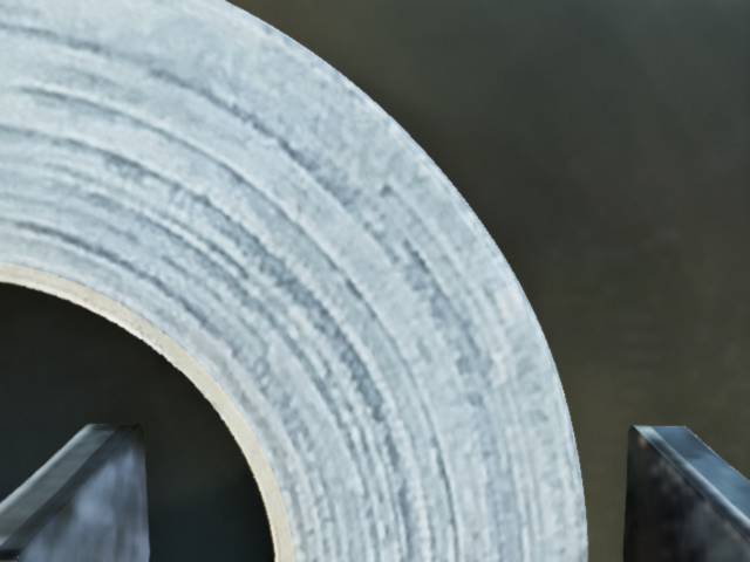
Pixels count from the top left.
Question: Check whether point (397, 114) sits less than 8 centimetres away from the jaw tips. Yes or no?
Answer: yes

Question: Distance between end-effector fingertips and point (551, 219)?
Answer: about 5.5 centimetres

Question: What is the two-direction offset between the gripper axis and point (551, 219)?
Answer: right by 3.0 centimetres, up by 3.6 centimetres

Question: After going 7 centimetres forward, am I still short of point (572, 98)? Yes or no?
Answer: no

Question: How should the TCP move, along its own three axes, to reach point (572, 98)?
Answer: right by 3.3 centimetres, up by 5.7 centimetres, forward by 2.9 centimetres

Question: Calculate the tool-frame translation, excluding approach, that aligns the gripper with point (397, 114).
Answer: right by 0.2 centimetres, up by 5.4 centimetres

